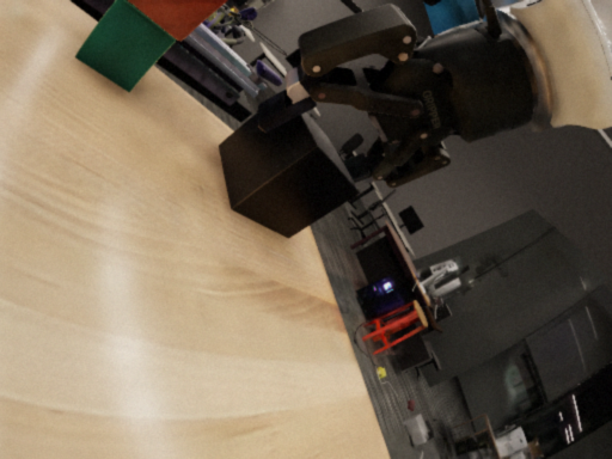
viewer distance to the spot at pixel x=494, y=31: 11.5 cm
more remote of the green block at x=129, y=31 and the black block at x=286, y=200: The black block
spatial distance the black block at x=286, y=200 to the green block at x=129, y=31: 14.3 cm
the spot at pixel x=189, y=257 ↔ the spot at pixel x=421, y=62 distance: 15.6 cm
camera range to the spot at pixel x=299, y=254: 23.7 cm
